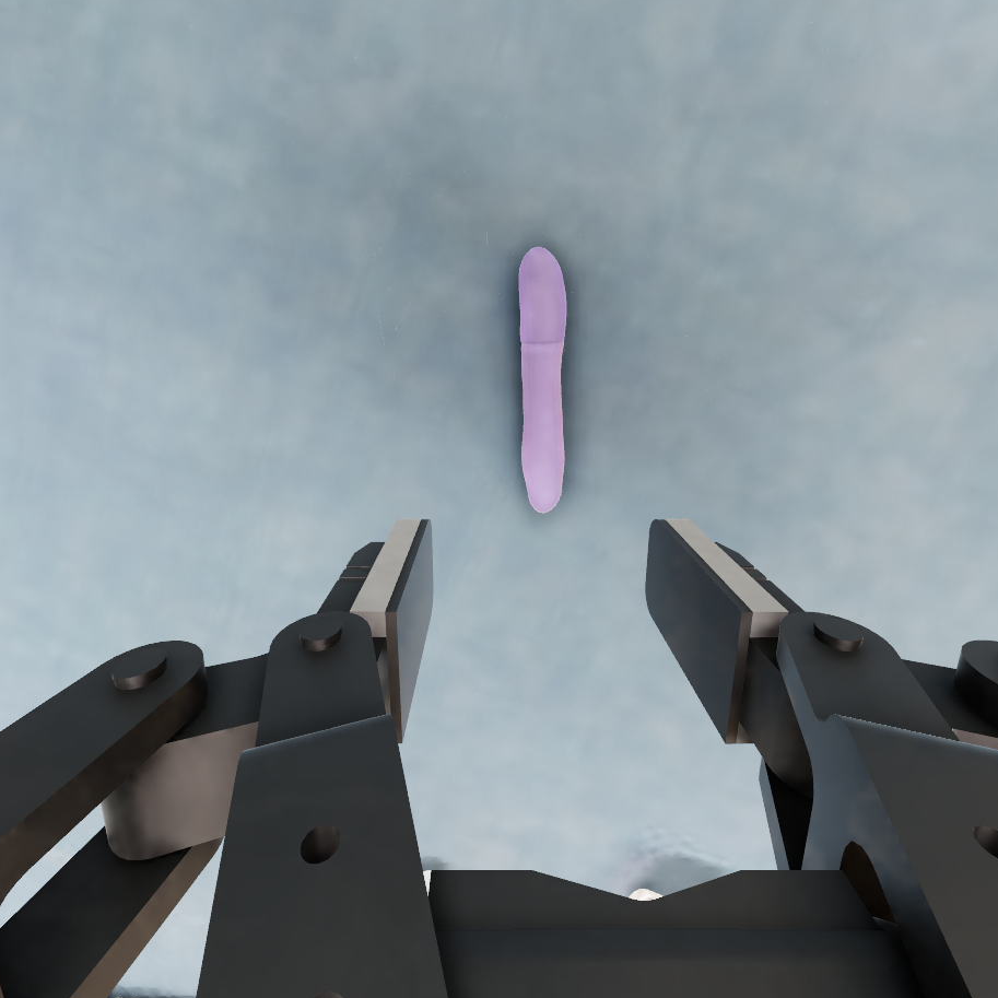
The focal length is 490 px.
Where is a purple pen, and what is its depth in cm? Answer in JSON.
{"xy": [548, 409], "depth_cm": 16.9}
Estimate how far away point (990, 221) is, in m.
0.164
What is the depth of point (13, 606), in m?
0.206
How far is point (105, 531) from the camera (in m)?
0.198
